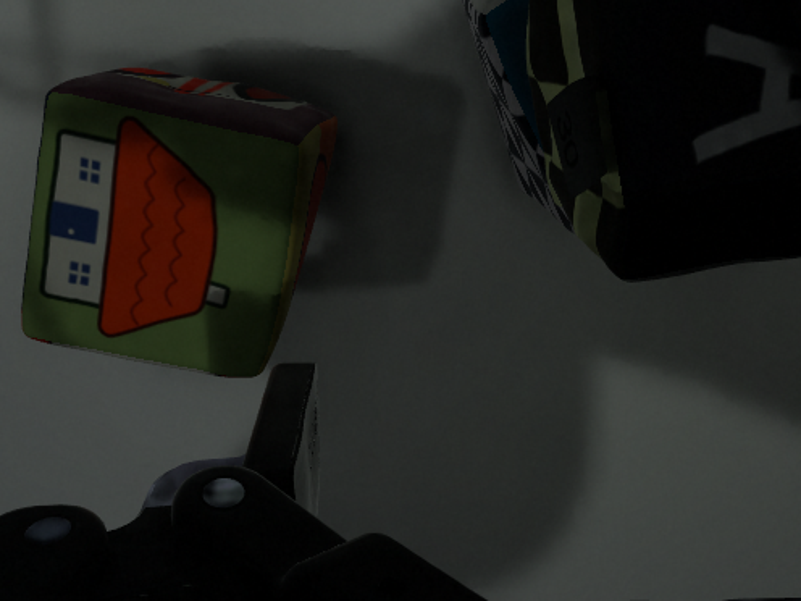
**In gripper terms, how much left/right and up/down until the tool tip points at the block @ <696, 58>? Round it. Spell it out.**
three centimetres right, five centimetres up

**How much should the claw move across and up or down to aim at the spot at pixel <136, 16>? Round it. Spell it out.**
twelve centimetres left, five centimetres up

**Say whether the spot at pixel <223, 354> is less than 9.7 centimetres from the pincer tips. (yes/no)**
no

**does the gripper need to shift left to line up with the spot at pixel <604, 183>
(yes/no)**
no

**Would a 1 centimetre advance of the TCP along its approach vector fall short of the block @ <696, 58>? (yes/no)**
yes

